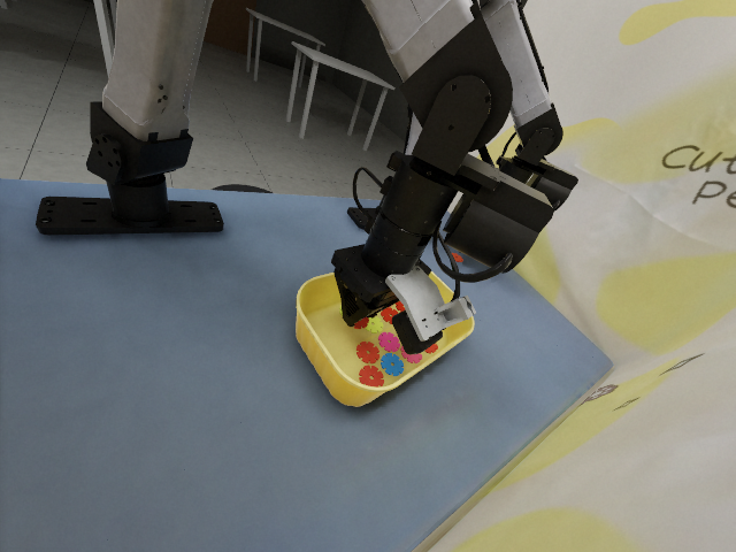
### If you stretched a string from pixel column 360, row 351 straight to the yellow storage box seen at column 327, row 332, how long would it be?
2 inches

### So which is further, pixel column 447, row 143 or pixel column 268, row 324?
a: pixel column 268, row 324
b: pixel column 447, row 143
a

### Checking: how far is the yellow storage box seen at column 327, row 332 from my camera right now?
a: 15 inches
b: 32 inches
a

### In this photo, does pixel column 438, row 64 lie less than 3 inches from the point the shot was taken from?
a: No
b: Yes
a

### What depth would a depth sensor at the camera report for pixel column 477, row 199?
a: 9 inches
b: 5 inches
a

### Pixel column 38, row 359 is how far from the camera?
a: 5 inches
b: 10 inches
b

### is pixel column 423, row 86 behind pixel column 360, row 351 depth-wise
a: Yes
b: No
b

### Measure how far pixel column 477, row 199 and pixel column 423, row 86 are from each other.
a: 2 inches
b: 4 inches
b

